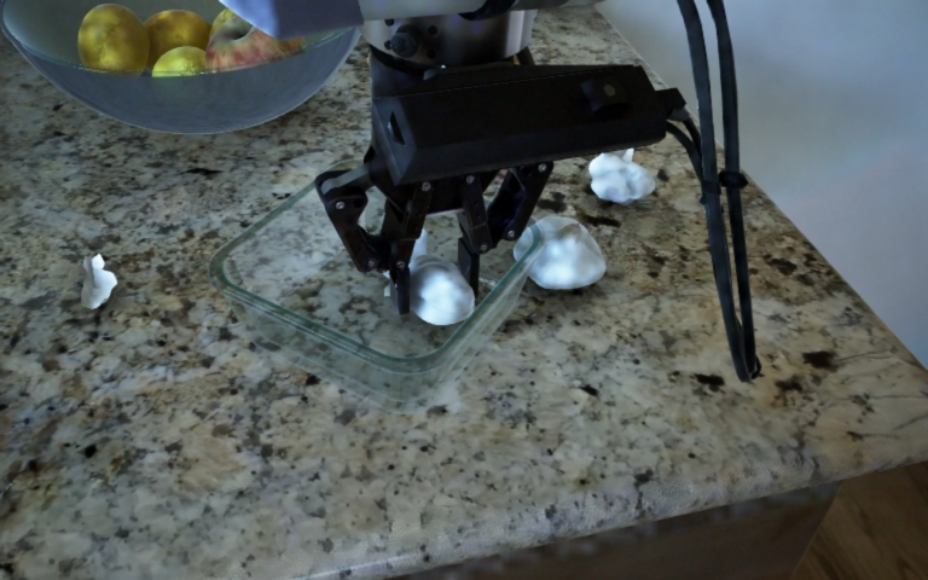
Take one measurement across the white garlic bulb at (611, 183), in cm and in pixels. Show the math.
True size ~ 3.9 cm
Endpoints: (596, 194), (638, 164)
Apparent size = sqrt((638 - 596)**2 + (194 - 164)**2) = 52 px
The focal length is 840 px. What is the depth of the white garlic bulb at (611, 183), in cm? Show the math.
Distance = focal length * true size / apparent size = 840 * 3.9 / 52 = 63.0 cm
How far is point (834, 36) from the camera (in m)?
1.11
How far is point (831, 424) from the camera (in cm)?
50.2
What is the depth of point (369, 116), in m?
0.75
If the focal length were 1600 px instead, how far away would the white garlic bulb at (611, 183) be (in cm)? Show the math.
Distance = focal length * true size / apparent size = 1600 * 3.9 / 52 = 120.0 cm
